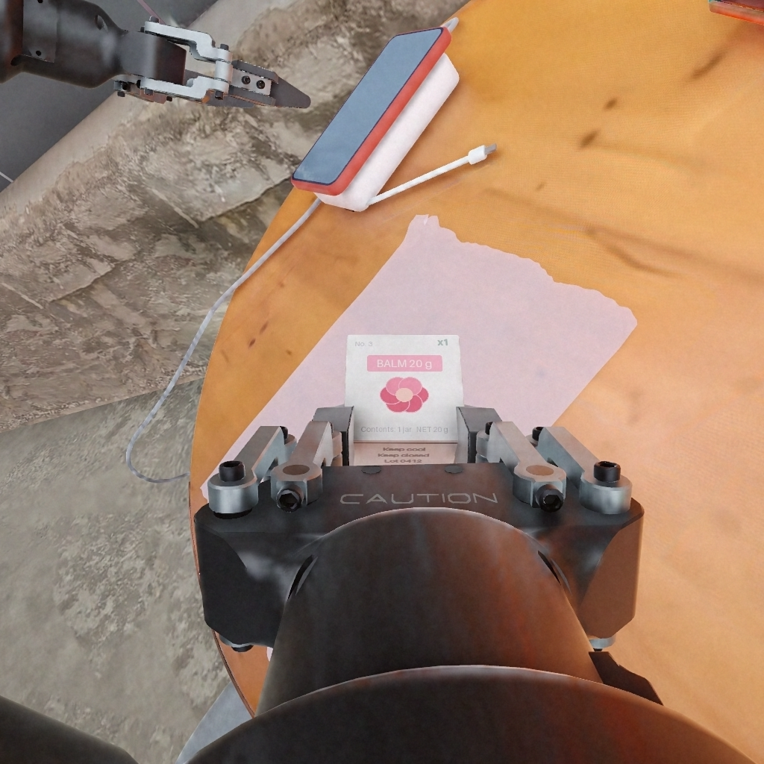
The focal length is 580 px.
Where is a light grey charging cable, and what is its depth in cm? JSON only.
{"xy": [283, 237], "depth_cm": 54.7}
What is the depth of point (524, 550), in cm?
9.0
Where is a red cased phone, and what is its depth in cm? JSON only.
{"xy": [351, 132], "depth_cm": 48.4}
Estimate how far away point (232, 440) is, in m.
0.45
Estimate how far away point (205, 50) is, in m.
0.35
